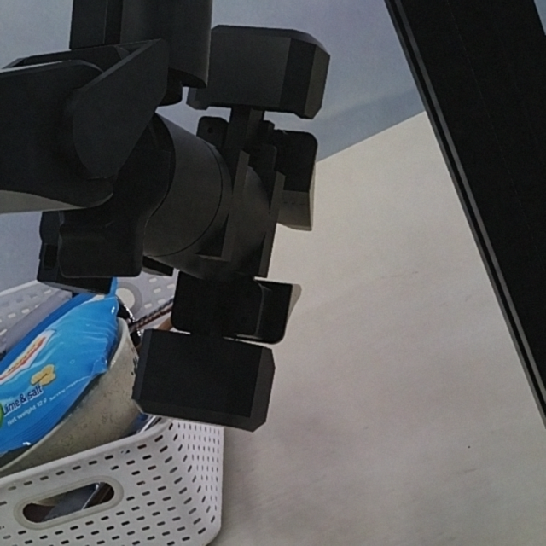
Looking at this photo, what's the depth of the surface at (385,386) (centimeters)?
114.1

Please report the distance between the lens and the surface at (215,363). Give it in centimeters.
87.1

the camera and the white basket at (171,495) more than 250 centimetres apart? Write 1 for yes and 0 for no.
0

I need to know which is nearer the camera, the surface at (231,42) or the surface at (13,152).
surface at (13,152)

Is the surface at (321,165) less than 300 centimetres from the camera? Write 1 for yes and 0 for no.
1

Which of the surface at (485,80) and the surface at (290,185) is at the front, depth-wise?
surface at (485,80)

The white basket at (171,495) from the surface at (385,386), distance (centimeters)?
16.3

